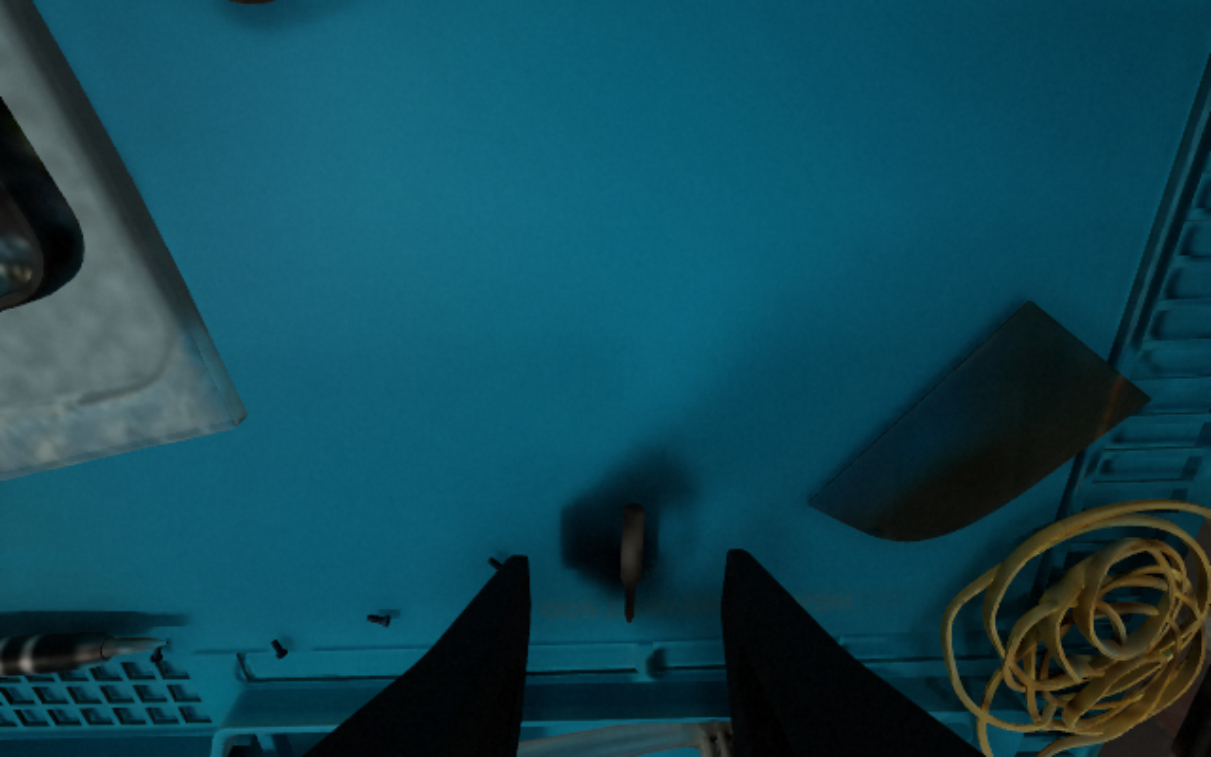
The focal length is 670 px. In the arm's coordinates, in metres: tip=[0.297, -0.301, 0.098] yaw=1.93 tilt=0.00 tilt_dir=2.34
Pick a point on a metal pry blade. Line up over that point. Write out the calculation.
Metal pry blade: pixel (994, 428)
Where the gripper would land: (625, 551)
Offset right in the picture ≈ 0.060 m
Offset up in the picture ≈ 0.026 m
Picture right, in the arm's axes = (cos(yaw), sin(yaw)) = (cos(1.93), sin(1.93)) = (-0.352, 0.936)
Picture up, in the arm's axes = (-sin(yaw), cos(yaw)) = (-0.936, -0.352)
Move = offset right · picture right + offset up · picture up = 0.060 · (-0.352, 0.936) + 0.026 · (-0.936, -0.352) = (-0.045, 0.047) m
New position = tip + move = (0.297, -0.301) + (-0.045, 0.047) = (0.252, -0.254) m
Distance to move = √((-0.045)² + 0.047²) = 0.065 m
Lined up before the move (within 0.02 m)? 0.065 ≥ 0.02, so no
